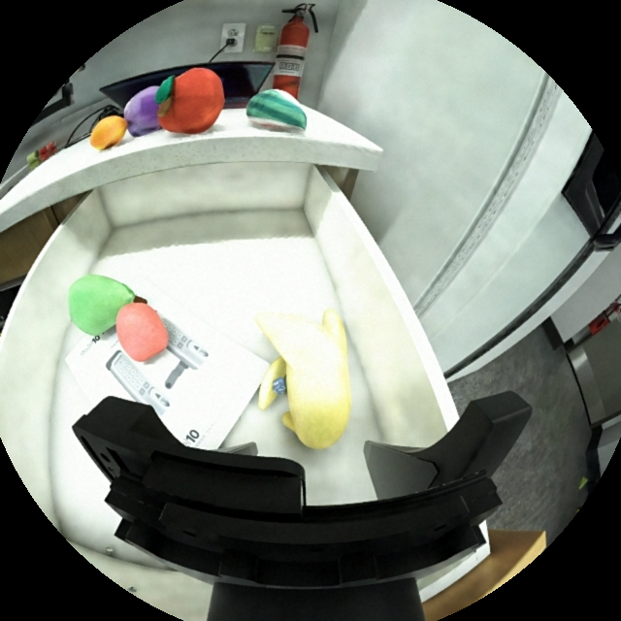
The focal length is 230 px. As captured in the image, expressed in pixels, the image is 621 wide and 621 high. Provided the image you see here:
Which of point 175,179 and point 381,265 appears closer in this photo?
point 381,265

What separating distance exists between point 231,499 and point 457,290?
0.910 feet

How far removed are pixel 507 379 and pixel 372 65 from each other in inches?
68.14

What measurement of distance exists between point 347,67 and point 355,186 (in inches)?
13.47

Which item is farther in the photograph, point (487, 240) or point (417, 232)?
point (417, 232)

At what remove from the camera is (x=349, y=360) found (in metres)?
0.23

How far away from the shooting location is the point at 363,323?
0.22 m

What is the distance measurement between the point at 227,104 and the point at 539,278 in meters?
0.60

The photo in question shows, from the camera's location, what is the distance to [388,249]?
355 mm

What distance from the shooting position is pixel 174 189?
0.29 metres

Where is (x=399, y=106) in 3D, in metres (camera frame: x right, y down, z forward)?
(0.138, -0.317, 0.240)

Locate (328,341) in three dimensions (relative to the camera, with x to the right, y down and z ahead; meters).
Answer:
(0.014, 0.024, 0.178)

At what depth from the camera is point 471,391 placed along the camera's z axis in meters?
1.01

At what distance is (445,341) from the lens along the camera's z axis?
0.30m

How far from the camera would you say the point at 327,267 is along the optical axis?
30.2 cm

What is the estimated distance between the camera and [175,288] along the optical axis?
0.25m

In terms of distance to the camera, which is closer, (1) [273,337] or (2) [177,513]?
(2) [177,513]
